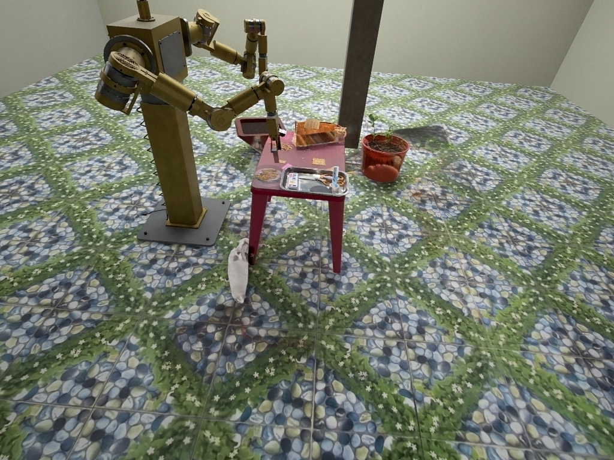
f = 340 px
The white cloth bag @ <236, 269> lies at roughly 1.69 m from the camera.
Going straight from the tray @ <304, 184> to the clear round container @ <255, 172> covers 0.25 m.
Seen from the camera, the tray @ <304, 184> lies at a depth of 1.55 m.
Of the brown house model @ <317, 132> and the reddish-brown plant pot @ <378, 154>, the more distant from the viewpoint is the reddish-brown plant pot.
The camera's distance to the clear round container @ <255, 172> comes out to 1.60 m.
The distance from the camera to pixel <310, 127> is 1.86 m.
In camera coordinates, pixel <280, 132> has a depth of 1.53 m.
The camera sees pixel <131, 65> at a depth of 1.08 m.
